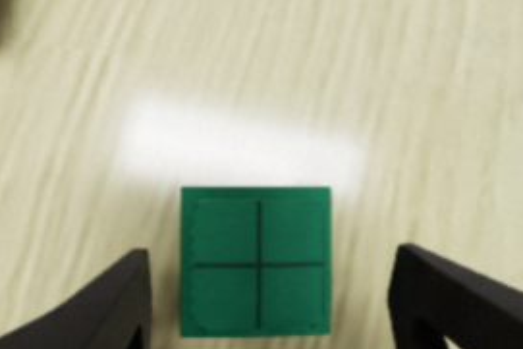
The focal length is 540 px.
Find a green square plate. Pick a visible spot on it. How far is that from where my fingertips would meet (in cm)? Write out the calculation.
Where the fingertips would meet: at (274, 275), depth ≈ 9.9 cm
Green square plate: at (242, 276), depth ≈ 10.3 cm
Forward = object depth - fingertip depth = 10.3 - 9.9 = 0.4 cm
Right of the fingertips ≈ -0.6 cm
Down from the fingertips ≈ 0.2 cm
Distance = sqrt(forward^2 + right^2 + down^2) = sqrt(0.4^2 + (-0.6)^2 + 0.2^2) = 0.7 cm
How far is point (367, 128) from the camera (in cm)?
15.3
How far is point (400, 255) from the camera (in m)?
0.094
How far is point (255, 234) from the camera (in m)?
0.105
